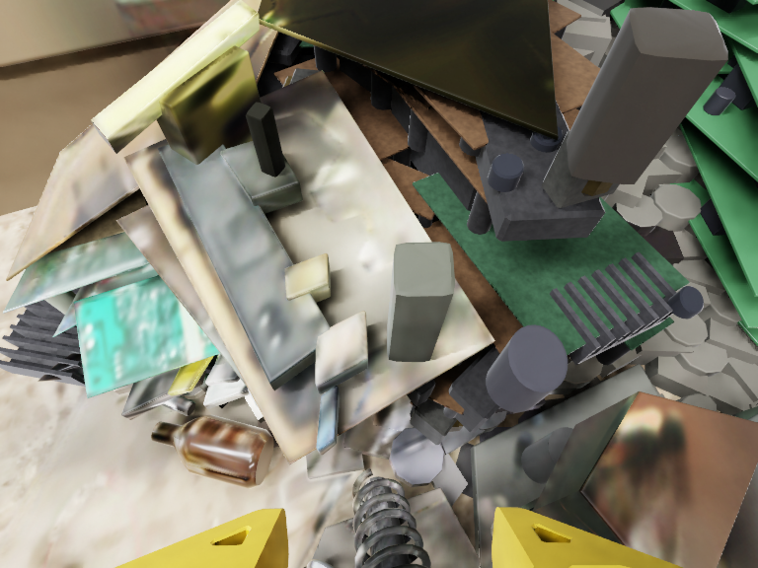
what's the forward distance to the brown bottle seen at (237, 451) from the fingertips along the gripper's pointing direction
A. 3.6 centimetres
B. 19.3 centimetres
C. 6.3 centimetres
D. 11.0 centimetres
D
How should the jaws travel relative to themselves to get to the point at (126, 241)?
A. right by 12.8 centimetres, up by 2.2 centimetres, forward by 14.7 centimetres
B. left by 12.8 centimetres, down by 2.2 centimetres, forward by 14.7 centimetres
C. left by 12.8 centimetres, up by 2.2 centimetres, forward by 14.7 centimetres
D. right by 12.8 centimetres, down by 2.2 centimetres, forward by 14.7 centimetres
C
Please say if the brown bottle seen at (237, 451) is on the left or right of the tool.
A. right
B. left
B
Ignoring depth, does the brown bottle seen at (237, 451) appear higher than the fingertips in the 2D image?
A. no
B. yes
B
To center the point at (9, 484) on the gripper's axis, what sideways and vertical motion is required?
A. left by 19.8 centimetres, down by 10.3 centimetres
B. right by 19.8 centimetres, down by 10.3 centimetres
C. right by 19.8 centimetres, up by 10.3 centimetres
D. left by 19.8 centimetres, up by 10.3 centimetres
A
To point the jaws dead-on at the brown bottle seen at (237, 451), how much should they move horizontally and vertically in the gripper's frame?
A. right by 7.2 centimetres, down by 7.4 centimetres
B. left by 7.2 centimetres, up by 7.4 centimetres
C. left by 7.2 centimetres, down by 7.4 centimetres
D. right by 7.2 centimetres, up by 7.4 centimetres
C
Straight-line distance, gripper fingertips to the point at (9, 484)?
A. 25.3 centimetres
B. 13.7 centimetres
A
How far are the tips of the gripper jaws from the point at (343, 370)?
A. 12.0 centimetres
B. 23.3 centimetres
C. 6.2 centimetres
C
